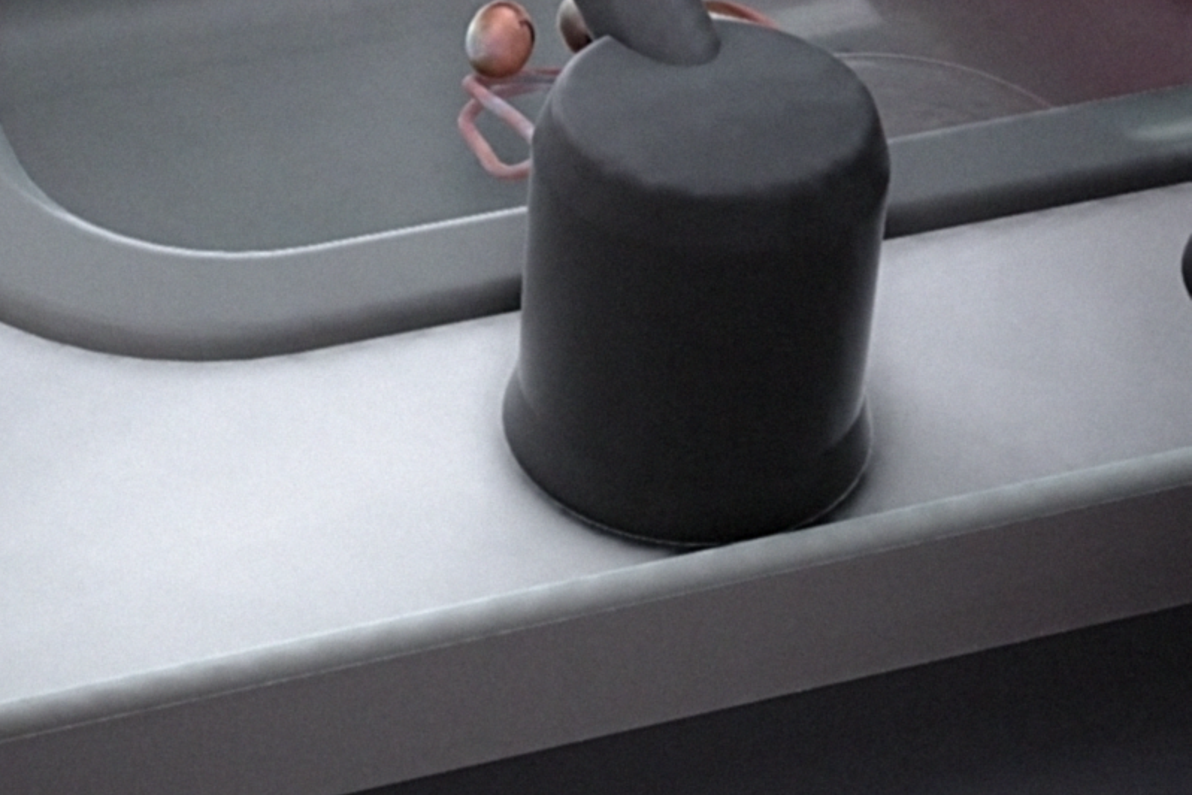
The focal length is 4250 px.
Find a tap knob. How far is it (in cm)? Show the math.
Location: (716, 283)
Endpoints: (530, 156), (888, 151)
Size in the image = sqrt((888 - 530)^2 + (156 - 151)^2) = 358 px
Actual size ≈ 3.5 cm
Distance = focal length * actual size / size in the image = 4250 * 3.5 / 358 = 41.6 cm
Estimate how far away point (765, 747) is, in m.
0.46
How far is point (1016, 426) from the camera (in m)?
0.45
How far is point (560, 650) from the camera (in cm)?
42.4
